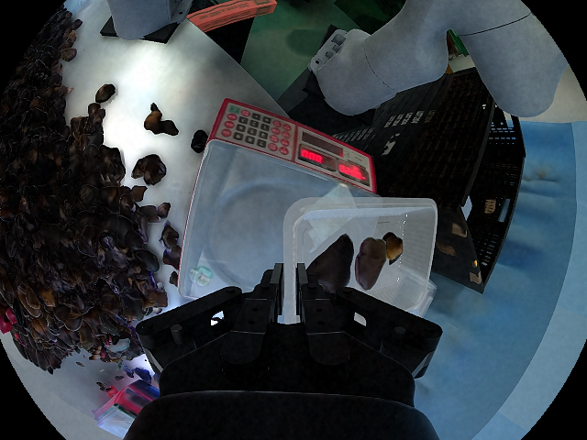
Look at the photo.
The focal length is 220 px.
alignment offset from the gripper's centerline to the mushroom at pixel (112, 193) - 30.4 cm to the left, 6.4 cm up
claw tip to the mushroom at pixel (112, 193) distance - 34.0 cm
